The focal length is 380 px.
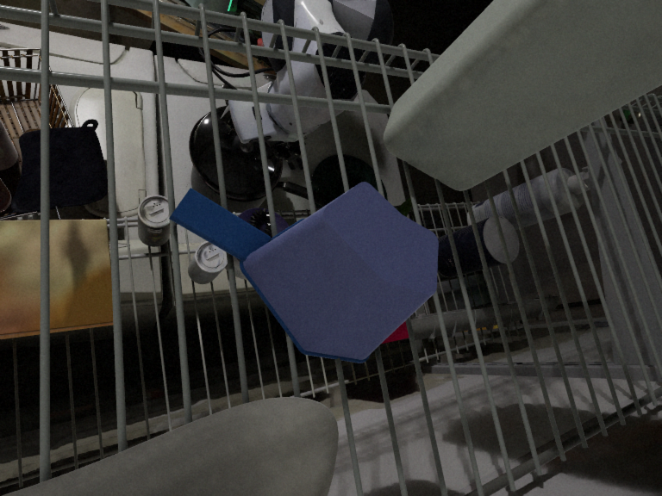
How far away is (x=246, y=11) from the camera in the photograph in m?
1.239

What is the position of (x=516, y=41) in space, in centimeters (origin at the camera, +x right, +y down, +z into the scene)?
(8.2, -9.2, 16.9)

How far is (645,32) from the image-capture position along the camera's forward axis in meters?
0.153

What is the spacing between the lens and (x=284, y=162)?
1020mm

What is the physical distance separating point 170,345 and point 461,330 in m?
1.307

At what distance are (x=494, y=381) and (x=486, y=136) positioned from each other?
433 millimetres

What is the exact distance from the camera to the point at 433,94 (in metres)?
0.212

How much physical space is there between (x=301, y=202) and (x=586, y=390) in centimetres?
74.7

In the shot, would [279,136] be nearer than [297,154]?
Yes

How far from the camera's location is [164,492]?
5.42 inches

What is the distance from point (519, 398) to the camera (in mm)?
248

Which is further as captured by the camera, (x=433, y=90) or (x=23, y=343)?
(x=23, y=343)

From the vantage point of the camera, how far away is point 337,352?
19.8cm

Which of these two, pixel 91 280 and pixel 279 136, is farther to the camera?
pixel 279 136

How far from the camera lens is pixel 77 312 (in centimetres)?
36.6

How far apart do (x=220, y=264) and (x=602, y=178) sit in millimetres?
457

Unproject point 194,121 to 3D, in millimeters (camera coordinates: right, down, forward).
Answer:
(-337, -311, 939)
